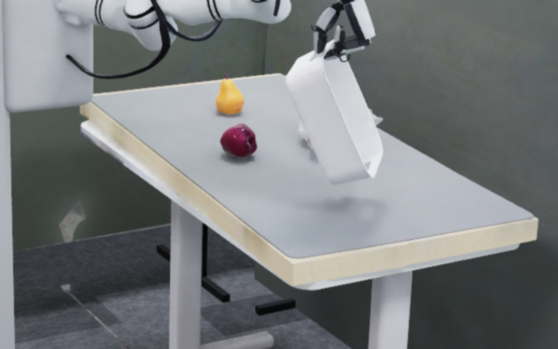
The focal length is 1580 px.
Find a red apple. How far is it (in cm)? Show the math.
Pixel: (234, 141)
Edges: (223, 150), (254, 134)
Size in the image = sqrt((254 - 223)^2 + (150 - 134)^2) = 35 px
Real size ≈ 8.3 cm
Depth = focal length * real size / size in the image = 1580 * 8.3 / 35 = 374.7 cm
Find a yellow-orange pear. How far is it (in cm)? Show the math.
Pixel: (224, 103)
Edges: (219, 91), (244, 99)
Size in the image = sqrt((244 - 219)^2 + (99 - 91)^2) = 26 px
Real size ≈ 6.8 cm
Depth = focal length * real size / size in the image = 1580 * 6.8 / 26 = 413.2 cm
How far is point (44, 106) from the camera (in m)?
3.369
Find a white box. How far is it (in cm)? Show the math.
Pixel: (343, 139)
Edges: (307, 53), (363, 179)
Size in the image = sqrt((363 - 307)^2 + (179 - 53)^2) = 138 px
Real size ≈ 29.9 cm
Depth = focal length * real size / size in the image = 1580 * 29.9 / 138 = 342.3 cm
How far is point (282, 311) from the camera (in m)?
4.790
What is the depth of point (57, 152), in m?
4.535
